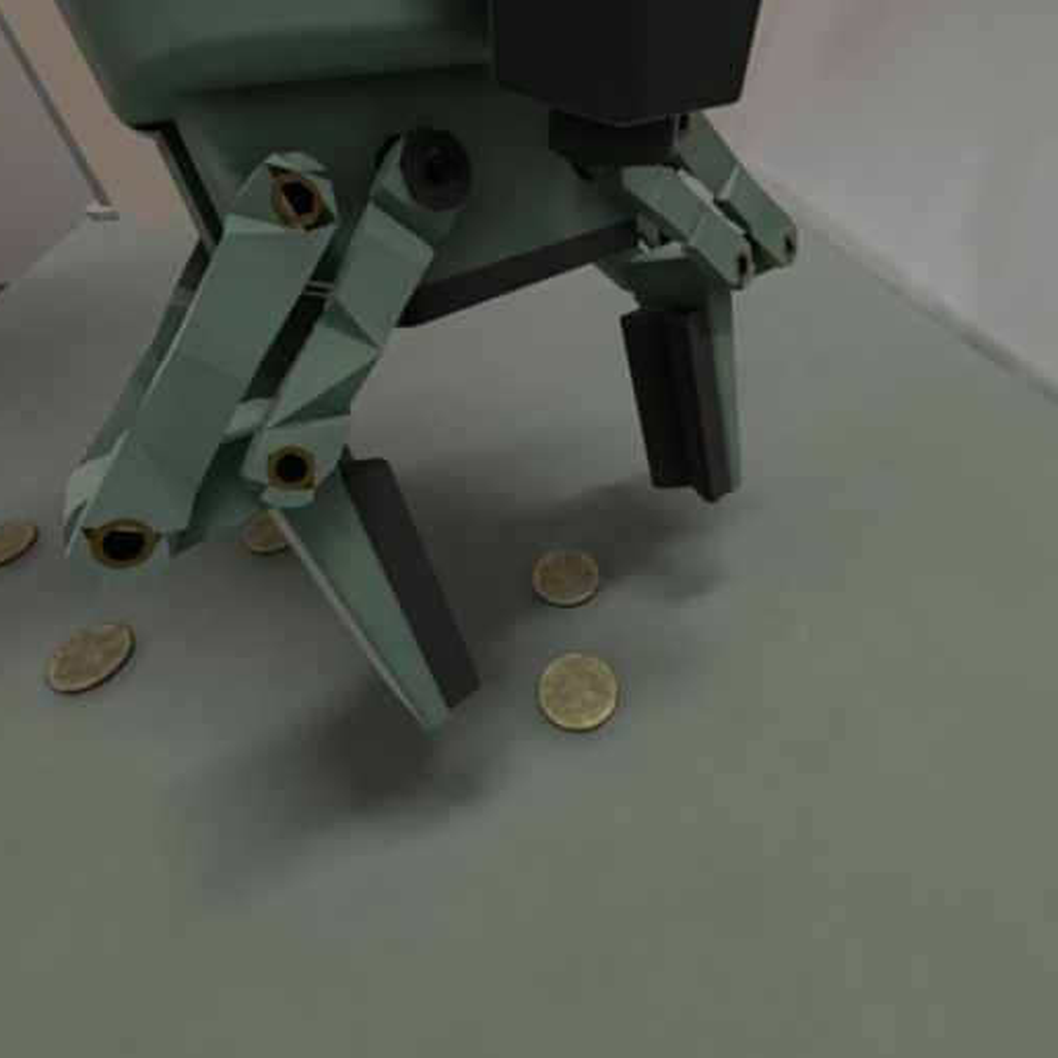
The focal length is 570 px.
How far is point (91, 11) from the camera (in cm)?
6.1
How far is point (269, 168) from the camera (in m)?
0.068
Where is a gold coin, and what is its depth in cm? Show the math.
Position in the image: (572, 679)
Opposite edges: (536, 692), (618, 692)
Apparent span = 618 - 536 = 82 px
True span ~ 2.2 cm
Distance = focal length * true span / apparent span = 570 * 2.2 / 82 = 15.3 cm
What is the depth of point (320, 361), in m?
0.076
